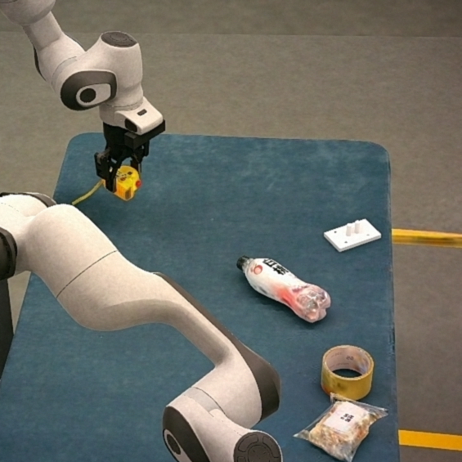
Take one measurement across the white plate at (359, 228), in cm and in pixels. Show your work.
Actual span ≈ 4.9 cm
Edge pixels: (348, 223), (356, 246)
Span in the image = √((356 − 348)² + (246 − 223)²) = 24 px
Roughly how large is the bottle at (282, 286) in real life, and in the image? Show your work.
Actual span ≈ 19.0 cm
Edge pixels: (244, 264), (325, 311)
Span in the image = √((325 − 244)² + (311 − 264)²) = 94 px
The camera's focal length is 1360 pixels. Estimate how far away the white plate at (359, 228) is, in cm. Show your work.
Depth = focal length × actual span / span in the image = 1360 × 4.9 / 24 = 277.7 cm
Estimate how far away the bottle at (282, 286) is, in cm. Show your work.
Depth = focal length × actual span / span in the image = 1360 × 19.0 / 94 = 274.9 cm
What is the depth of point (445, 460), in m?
3.31
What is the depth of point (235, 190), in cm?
292.6
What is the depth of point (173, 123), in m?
4.52
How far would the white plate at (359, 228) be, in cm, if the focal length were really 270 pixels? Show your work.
Depth = focal length × actual span / span in the image = 270 × 4.9 / 24 = 55.1 cm
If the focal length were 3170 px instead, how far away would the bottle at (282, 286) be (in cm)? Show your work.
Depth = focal length × actual span / span in the image = 3170 × 19.0 / 94 = 640.7 cm
